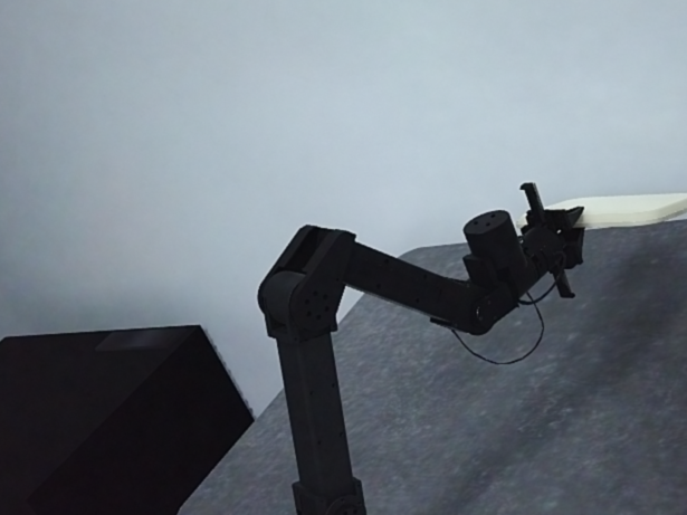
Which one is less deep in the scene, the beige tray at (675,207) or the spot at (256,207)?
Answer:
the beige tray at (675,207)
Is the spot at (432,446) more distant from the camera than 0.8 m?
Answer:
yes
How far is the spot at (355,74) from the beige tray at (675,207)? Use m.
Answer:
about 0.7 m
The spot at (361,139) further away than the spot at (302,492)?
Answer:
yes
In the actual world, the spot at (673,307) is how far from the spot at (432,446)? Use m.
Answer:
about 0.4 m
